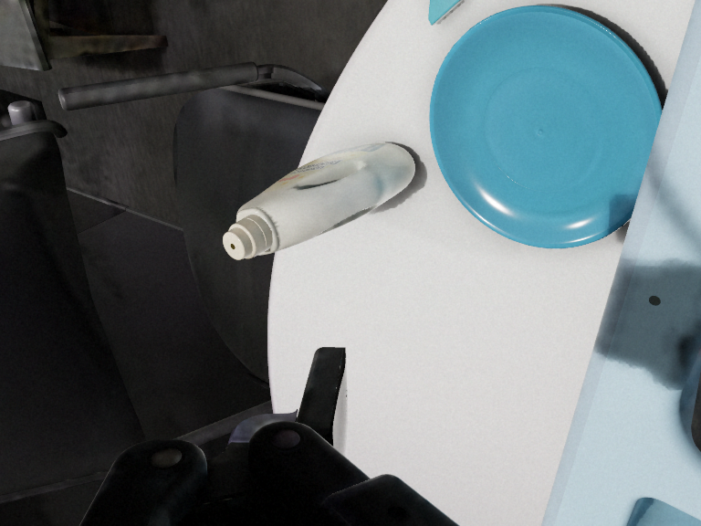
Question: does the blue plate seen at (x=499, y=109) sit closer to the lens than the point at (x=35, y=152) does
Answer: yes

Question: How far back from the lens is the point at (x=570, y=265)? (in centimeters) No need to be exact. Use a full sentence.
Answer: The camera sees the point at (x=570, y=265) at a depth of 30 cm.

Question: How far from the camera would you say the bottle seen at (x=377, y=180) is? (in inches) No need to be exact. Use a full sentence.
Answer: Measured from the camera, the bottle seen at (x=377, y=180) is 12 in away.

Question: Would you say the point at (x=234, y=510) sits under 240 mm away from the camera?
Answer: yes

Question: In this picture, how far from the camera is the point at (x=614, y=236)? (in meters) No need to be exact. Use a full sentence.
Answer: The point at (x=614, y=236) is at a depth of 0.28 m.

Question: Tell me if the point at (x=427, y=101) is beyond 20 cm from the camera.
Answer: yes

